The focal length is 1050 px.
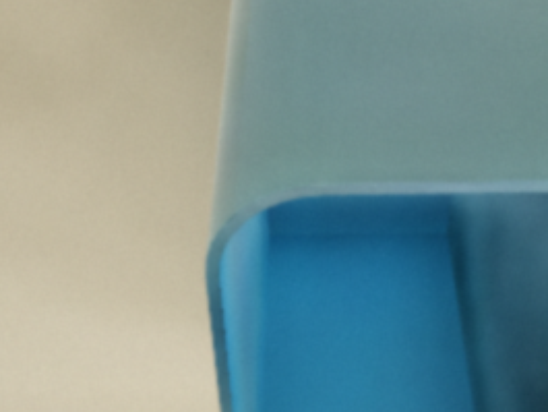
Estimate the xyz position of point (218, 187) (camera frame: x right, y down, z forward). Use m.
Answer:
(-0.007, -0.002, 0.127)

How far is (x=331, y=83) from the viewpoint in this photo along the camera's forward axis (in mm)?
129

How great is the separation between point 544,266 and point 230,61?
0.052m

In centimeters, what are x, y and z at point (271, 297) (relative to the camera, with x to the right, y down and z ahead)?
(0.0, 2.0, 23.6)

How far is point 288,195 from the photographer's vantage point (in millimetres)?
115

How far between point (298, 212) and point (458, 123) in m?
0.126

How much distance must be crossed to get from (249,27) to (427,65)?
0.093 feet

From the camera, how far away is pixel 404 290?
23.6 cm

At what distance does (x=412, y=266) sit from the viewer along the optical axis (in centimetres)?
24.2

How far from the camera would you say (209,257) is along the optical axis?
122 mm

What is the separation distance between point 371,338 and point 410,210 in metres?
0.036

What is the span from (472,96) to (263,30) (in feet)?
0.106

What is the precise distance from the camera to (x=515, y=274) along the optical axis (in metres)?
0.165

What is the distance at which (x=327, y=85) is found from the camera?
0.422 feet

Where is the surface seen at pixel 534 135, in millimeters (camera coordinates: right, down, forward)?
(30, -8, 120)

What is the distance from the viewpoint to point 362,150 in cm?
11.9

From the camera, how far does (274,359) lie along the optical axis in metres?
0.222

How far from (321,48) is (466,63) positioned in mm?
18
